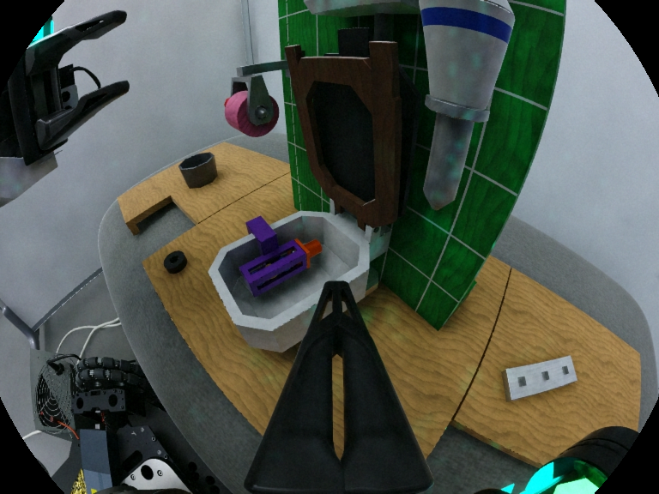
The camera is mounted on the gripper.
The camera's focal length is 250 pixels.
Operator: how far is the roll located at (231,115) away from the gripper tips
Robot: 137 mm
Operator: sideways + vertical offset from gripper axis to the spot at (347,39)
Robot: right 4 mm, up 99 mm
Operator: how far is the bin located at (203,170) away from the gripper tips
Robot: 301 mm
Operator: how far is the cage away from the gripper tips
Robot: 75 mm
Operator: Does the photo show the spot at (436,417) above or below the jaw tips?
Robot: below
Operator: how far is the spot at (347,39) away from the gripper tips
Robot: 109 mm
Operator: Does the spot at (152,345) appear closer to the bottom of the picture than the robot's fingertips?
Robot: yes
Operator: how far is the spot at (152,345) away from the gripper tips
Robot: 228 mm
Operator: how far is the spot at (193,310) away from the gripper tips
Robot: 146 mm
